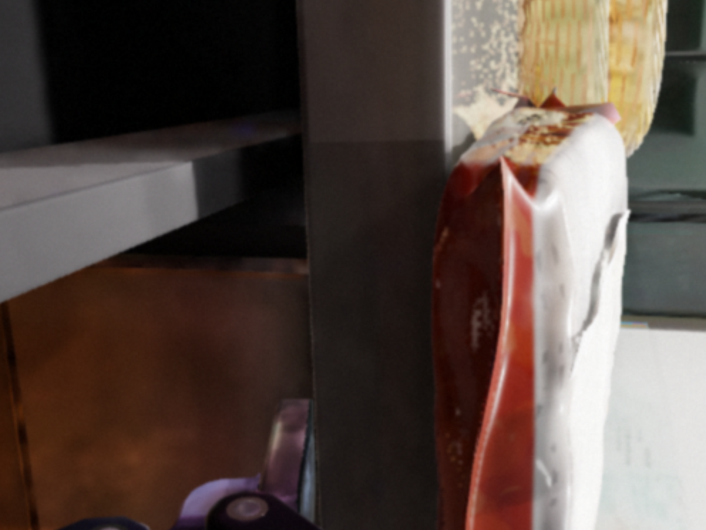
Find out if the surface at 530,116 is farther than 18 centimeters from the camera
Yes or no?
Yes
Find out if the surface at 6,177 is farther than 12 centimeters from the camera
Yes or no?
Yes
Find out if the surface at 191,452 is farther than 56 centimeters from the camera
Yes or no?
No
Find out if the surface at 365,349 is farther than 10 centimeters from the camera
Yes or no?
Yes
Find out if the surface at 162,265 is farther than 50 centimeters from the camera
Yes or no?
No
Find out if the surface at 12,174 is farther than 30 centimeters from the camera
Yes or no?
No
